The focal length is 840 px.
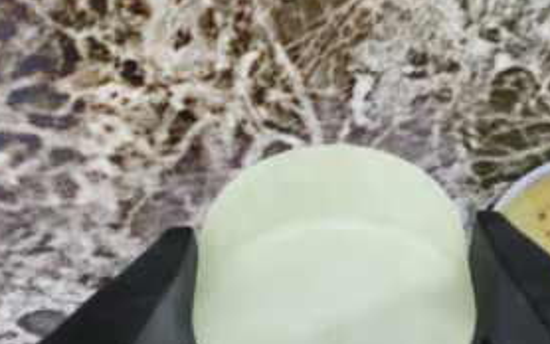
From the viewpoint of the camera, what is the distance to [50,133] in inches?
9.08

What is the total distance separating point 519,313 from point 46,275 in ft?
0.71

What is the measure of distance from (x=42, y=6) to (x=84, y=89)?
24 mm

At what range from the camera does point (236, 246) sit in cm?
8.0

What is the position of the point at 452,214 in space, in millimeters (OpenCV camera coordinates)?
(19, 5, 88)

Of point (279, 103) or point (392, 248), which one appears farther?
point (279, 103)

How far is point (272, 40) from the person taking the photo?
213mm

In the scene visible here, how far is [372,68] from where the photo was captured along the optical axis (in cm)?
21.7

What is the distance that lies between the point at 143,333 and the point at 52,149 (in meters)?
0.18

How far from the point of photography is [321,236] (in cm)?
7.8

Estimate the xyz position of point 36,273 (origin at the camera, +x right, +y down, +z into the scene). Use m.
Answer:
(-0.073, 0.031, 0.262)

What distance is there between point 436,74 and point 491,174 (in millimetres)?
38

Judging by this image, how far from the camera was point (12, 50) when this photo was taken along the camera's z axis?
0.21m

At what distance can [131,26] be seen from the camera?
0.21m

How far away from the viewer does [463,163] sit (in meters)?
0.23

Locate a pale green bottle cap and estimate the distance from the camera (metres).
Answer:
(277,295), 0.082 metres
